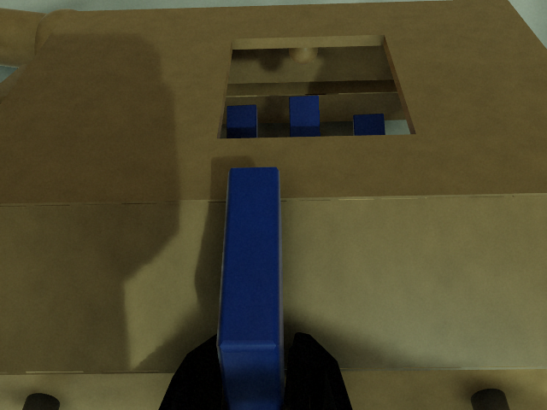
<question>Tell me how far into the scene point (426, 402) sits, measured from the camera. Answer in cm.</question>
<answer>The camera is separated from point (426, 402) by 10.5 cm.</answer>
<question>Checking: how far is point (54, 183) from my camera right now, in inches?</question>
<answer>Point (54, 183) sits 4.2 in from the camera.</answer>
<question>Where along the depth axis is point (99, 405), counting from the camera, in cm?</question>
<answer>Seen from the camera, point (99, 405) lies at a depth of 10.6 cm.</answer>
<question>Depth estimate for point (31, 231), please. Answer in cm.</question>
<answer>The camera is separated from point (31, 231) by 10.3 cm.</answer>
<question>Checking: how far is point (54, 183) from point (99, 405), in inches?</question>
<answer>Point (54, 183) and point (99, 405) sit about 1.6 in from each other.</answer>
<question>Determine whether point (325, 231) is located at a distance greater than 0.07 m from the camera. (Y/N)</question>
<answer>Y</answer>
